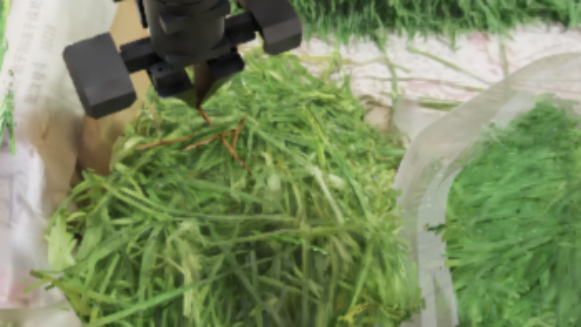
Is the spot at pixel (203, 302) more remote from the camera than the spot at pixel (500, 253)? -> nope
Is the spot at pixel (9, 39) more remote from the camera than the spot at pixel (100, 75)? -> yep
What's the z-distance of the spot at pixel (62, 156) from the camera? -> 0.484 m
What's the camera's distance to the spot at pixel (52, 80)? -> 0.498 m
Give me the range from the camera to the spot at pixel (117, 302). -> 0.512 m
